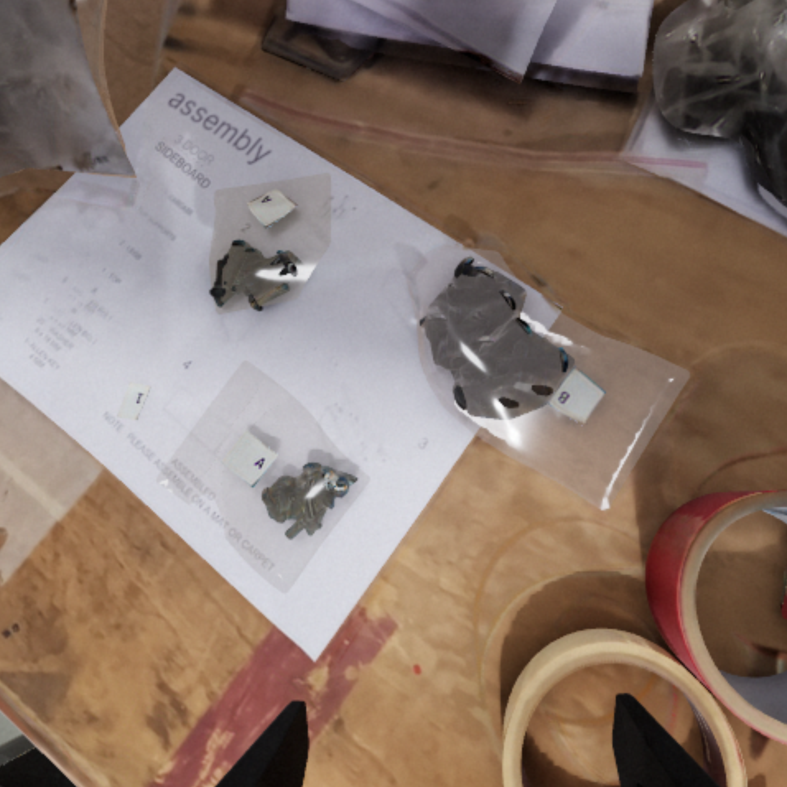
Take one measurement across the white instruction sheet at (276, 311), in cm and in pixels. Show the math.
Physical size ≈ 21.3 cm
Opposite edges: (124, 484), (380, 194)
Size in pixels = sqrt((380 - 124)^2 + (484 - 194)^2) = 387 px
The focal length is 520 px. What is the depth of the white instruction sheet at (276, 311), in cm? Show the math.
Depth = focal length * physical size / size in pixels = 520 * 21.3 / 387 = 28.6 cm
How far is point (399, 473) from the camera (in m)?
0.267
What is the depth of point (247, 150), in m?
0.323
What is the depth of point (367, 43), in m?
0.332
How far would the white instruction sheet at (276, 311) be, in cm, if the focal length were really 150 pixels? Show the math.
Depth = focal length * physical size / size in pixels = 150 * 21.3 / 387 = 8.3 cm
